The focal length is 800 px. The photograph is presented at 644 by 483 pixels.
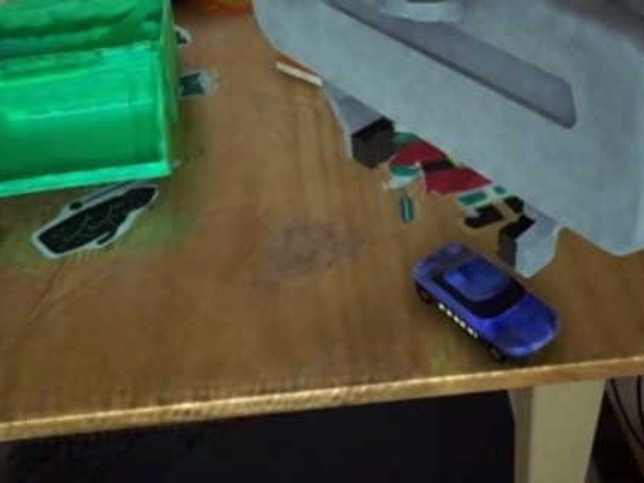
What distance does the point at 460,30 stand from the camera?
10.15 inches

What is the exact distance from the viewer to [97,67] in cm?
46.7

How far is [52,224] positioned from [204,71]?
0.163m

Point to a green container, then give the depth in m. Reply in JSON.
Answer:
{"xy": [53, 71], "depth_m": 0.466}

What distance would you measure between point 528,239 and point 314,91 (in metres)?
0.256

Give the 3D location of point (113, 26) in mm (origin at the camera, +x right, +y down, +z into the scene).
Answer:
(-139, -143, 530)

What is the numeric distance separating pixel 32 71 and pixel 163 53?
0.077 metres

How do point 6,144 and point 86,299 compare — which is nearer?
point 86,299

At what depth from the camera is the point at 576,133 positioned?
0.236 metres

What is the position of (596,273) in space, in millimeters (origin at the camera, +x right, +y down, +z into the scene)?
(131, 15, 384)

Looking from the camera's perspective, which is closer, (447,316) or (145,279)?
(447,316)

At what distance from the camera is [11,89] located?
1.550ft

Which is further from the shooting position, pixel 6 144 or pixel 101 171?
pixel 6 144

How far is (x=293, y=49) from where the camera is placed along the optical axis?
343 mm

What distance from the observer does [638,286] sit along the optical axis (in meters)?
0.377

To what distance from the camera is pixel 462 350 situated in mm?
359

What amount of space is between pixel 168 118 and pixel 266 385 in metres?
0.186

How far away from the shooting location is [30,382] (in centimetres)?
36.7
